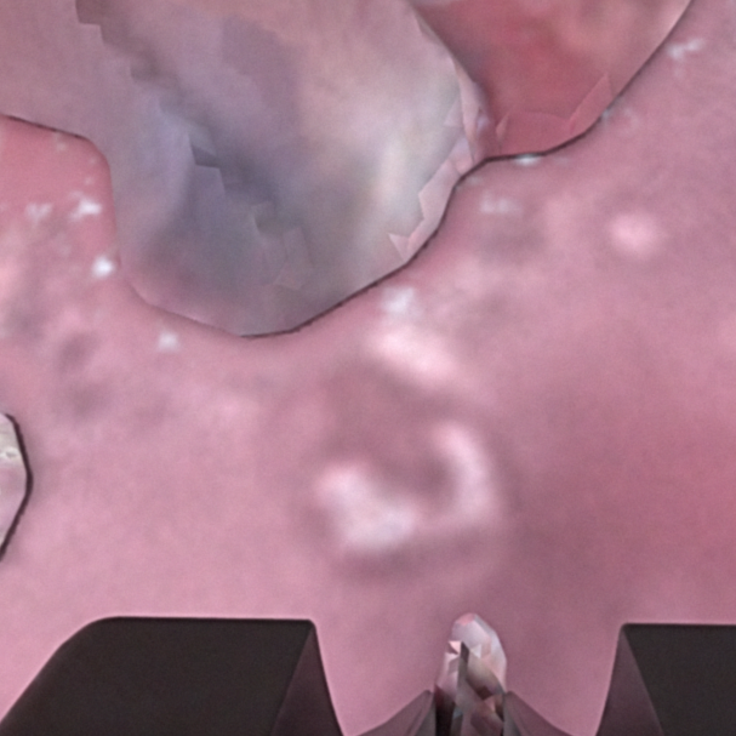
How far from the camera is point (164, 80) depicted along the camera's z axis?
210mm

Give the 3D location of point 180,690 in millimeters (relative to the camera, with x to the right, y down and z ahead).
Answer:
(-13, 22, 46)

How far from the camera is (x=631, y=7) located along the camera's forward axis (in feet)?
0.648

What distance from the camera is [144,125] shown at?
21.0cm

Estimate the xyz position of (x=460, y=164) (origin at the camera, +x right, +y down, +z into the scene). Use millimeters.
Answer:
(34, -77, 204)

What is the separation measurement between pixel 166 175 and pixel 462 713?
18.9cm

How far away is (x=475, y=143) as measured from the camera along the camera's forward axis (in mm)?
201

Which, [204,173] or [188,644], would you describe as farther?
[204,173]

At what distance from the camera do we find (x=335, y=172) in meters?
0.198

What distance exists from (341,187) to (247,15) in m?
0.075

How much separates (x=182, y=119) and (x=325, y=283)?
0.076 metres

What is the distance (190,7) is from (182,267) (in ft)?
0.323

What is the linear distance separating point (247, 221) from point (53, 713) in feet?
0.549

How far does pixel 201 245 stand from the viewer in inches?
8.33

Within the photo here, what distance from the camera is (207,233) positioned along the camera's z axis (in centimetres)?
20.8

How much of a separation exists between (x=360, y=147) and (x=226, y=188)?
0.048m

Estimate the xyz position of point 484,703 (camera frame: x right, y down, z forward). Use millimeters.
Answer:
(28, 76, 143)

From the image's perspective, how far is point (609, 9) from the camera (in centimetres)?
19.8

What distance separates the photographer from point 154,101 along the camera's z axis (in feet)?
0.673

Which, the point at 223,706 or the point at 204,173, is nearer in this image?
the point at 223,706
